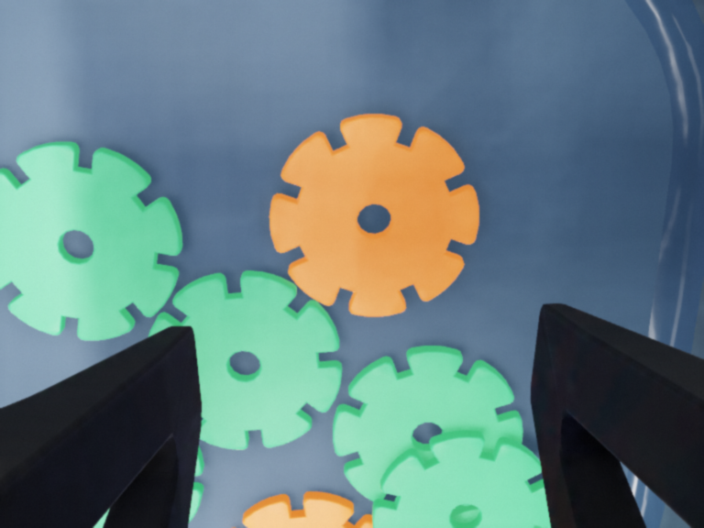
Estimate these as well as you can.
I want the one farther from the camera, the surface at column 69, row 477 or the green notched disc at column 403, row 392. The green notched disc at column 403, row 392.
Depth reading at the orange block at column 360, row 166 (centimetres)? Around 12.8 cm.
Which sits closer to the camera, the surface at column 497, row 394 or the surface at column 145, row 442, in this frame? The surface at column 145, row 442.
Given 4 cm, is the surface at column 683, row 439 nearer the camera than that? No.
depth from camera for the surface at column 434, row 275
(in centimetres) Around 13.5 cm.
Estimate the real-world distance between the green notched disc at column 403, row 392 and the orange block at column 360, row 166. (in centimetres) Around 4.0 cm.
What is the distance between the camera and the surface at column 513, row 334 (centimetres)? Around 14.1 cm.
